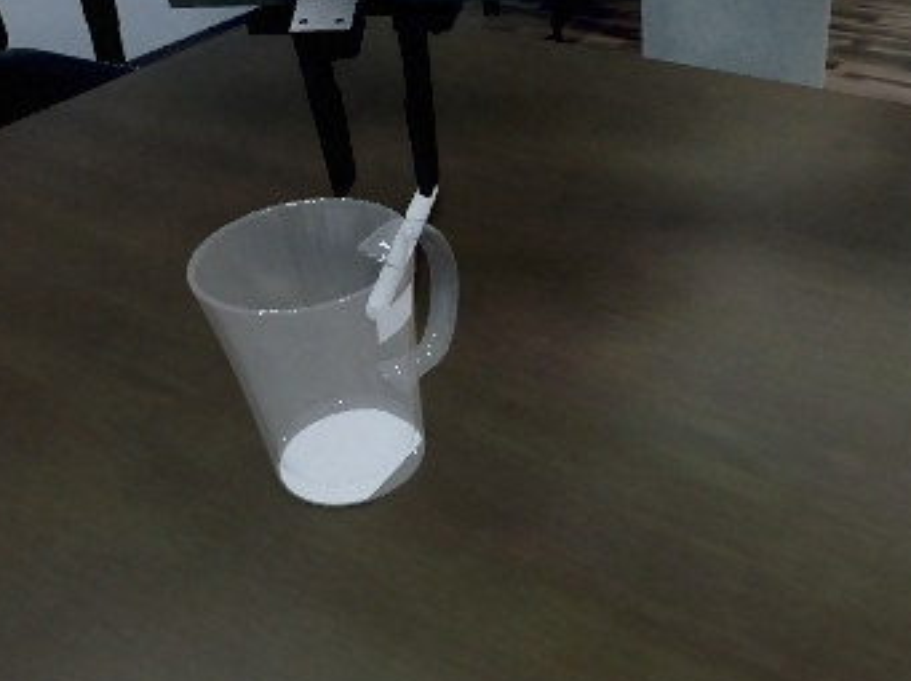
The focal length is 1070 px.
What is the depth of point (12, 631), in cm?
39.4
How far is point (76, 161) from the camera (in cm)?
71.9
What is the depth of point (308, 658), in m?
0.38
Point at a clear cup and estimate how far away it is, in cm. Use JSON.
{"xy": [327, 295], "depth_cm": 44.9}
